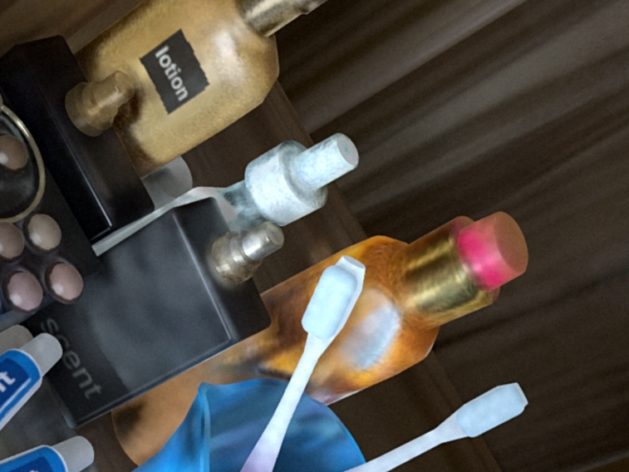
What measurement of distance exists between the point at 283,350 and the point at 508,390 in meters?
0.097

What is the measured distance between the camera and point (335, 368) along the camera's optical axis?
0.479 m

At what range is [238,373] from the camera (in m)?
0.499

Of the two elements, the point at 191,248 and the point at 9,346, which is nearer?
the point at 191,248

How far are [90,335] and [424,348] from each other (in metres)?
0.146

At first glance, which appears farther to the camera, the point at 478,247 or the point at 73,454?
the point at 73,454

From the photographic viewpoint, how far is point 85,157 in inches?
19.05

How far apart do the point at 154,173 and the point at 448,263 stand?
167 millimetres

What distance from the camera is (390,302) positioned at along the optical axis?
468 millimetres

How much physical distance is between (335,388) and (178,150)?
0.126 metres

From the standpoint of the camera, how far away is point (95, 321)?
0.499m

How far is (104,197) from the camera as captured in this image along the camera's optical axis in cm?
48.3

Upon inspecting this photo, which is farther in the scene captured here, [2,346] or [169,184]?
[169,184]

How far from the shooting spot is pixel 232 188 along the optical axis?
515 mm

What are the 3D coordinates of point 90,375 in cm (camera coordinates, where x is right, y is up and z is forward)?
(-10.0, -6.2, 50.6)

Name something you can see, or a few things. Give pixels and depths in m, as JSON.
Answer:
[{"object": "toothbrush", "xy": [459, 426], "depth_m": 0.498}]

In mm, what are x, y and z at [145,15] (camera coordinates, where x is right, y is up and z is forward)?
(-72, 94, 488)

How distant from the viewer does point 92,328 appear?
19.70 inches
